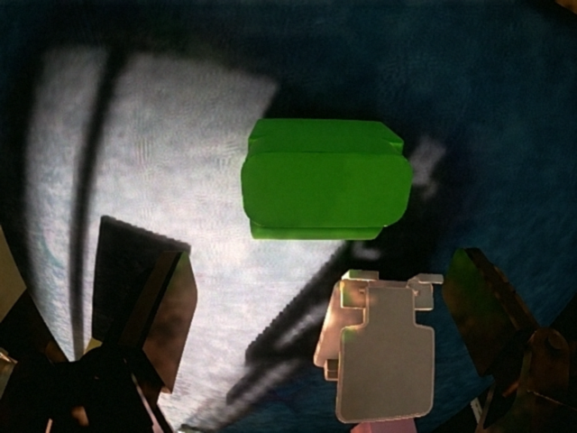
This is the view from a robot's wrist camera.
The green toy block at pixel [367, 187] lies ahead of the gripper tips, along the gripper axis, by 2 cm.
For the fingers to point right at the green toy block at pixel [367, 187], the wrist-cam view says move up.
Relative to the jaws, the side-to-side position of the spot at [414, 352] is 7 cm right.
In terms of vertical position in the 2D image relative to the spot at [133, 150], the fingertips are further down.
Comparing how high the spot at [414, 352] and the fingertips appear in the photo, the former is lower.
